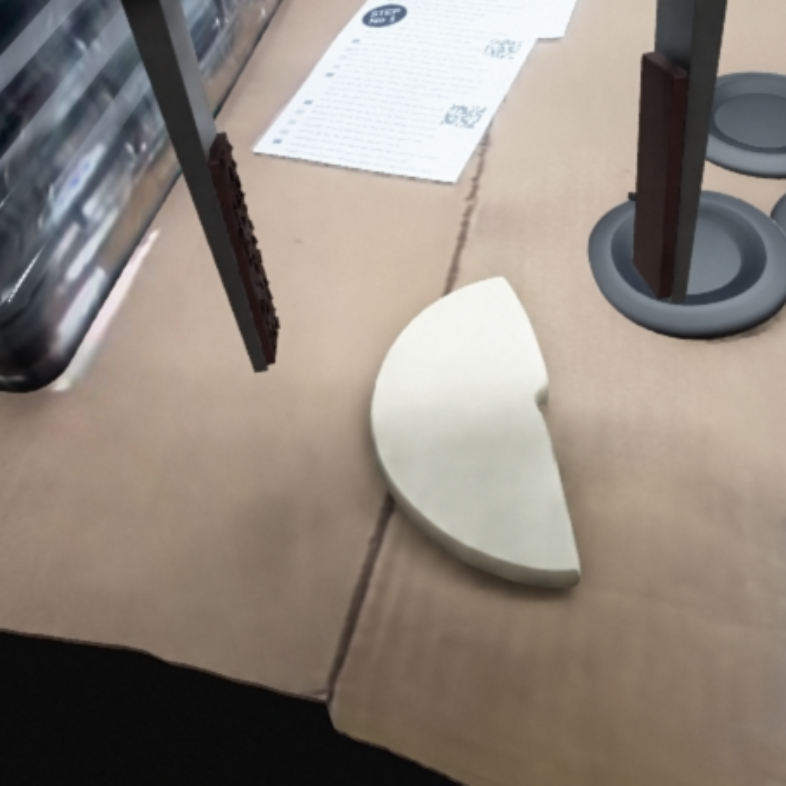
<question>will need to grip the cream half disc at x=470, y=412, how wide is it</question>
<answer>about 4.9 centimetres</answer>
<question>need distance the cream half disc at x=470, y=412 to the printed paper sheets at x=430, y=52</question>
<answer>about 21.0 centimetres</answer>
<question>For my depth test, please say which of the cream half disc at x=470, y=412 and the printed paper sheets at x=430, y=52 is the farther object.</question>
<answer>the printed paper sheets</answer>
